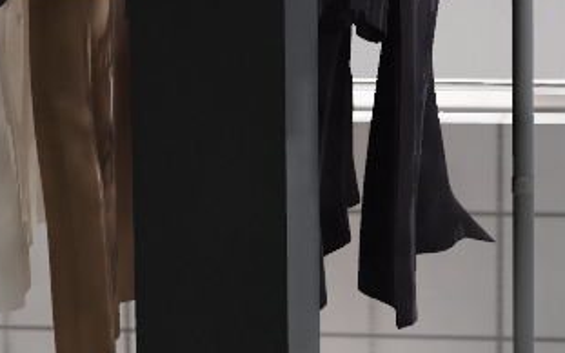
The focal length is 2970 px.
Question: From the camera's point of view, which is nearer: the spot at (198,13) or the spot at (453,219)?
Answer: The spot at (198,13)

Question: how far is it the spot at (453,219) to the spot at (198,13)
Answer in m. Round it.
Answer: 1.0 metres

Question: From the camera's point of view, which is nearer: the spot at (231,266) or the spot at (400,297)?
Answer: The spot at (231,266)

